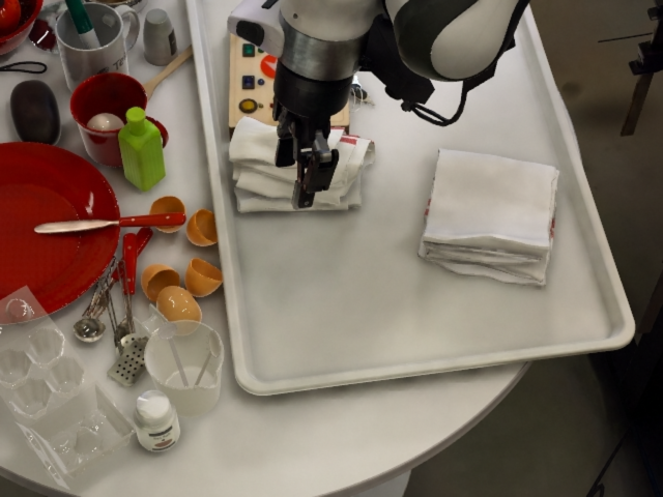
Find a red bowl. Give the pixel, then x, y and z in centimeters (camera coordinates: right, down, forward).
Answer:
(6, 44), at (-41.3, -26.0, 173.4)

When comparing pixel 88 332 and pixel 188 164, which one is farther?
pixel 188 164

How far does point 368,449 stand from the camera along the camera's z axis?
1.47 metres

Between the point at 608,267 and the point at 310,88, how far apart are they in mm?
477

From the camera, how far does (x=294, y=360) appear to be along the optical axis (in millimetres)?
1523

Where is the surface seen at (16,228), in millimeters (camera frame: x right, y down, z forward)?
(-374, -24, 1616)

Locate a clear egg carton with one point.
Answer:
(52, 362)

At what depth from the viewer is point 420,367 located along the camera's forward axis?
149.2 centimetres

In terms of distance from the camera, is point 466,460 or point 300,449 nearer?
point 300,449

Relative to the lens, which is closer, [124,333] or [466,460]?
[124,333]

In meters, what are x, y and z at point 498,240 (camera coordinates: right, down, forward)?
(0.191, -0.009, 1.557)

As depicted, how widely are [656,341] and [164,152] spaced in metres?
0.84

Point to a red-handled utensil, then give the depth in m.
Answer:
(132,239), 1.593 m

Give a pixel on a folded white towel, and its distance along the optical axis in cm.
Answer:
[467,212], 161.5 cm

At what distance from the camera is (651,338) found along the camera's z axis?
2.09 meters

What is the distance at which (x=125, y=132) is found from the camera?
1591 millimetres

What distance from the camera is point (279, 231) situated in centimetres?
162.1

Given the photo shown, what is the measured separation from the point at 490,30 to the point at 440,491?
4.002ft

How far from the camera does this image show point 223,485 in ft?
4.73

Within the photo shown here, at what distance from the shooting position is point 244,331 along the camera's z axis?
152.8 centimetres

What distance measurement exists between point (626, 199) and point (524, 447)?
0.57 metres
